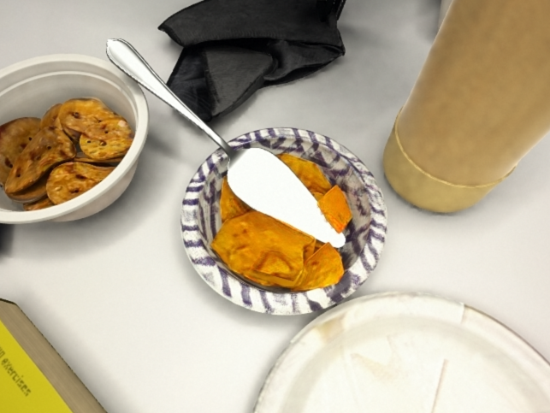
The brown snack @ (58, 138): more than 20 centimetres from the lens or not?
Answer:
yes
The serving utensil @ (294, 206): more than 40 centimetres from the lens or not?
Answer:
no
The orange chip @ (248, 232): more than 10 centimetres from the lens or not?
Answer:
yes
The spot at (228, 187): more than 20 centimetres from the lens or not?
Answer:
yes
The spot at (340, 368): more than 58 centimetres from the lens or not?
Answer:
no
